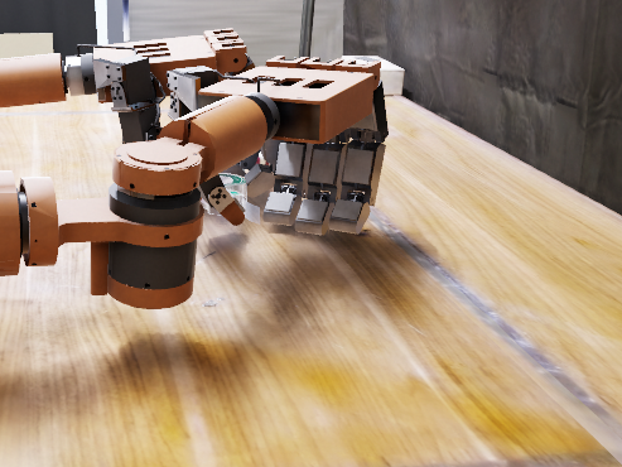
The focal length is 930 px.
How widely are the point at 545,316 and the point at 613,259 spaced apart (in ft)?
0.560

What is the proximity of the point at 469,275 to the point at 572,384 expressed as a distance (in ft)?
0.668

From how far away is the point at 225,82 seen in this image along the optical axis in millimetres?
838

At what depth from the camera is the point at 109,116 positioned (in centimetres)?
142.8

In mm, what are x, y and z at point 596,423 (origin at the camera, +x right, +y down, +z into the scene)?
(181, 124, 626)

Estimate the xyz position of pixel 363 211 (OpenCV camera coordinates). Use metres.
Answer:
(0.049, -0.021, 0.927)

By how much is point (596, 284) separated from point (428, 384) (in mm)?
265

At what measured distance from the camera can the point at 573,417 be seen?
63.2 centimetres

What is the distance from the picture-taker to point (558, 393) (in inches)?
26.06

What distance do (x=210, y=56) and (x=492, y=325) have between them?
39.7 centimetres

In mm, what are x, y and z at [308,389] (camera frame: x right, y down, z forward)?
(-3, 108, 643)

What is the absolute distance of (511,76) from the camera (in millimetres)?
1357

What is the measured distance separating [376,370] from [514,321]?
0.153 metres

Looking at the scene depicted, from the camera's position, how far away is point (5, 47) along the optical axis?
8.674 feet

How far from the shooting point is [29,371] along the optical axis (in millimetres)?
639

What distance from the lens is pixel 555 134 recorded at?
126.6 centimetres

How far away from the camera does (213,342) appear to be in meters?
0.702
